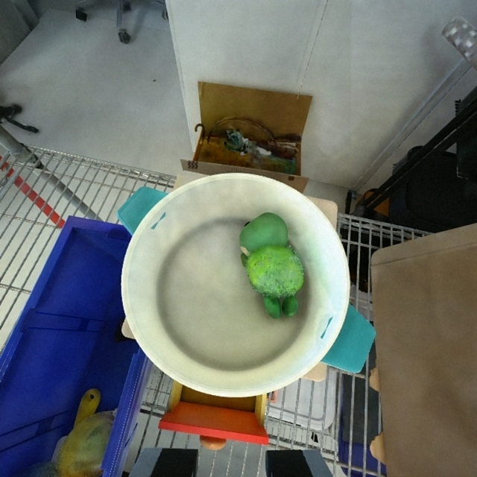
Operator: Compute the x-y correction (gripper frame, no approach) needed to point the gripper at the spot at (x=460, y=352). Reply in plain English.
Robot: Aligning the claw with the spot at (x=460, y=352) in the gripper's own frame takes 10.7 inches right and 1.0 inches down.
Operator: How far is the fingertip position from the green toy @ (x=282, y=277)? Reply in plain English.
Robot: The separation between the fingertips and the green toy @ (x=282, y=277) measures 4.4 inches.
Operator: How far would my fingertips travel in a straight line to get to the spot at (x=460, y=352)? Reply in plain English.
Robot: The distance separating the spot at (x=460, y=352) from the fingertips is 14.0 inches.
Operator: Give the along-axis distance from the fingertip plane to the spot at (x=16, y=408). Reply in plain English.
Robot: Along where the gripper points, the separation between its tips and the spot at (x=16, y=408) is 8.4 inches.
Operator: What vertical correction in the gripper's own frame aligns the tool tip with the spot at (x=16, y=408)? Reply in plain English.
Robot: In the tool frame, the vertical correction needed to align with the spot at (x=16, y=408) is 2.9 inches down.
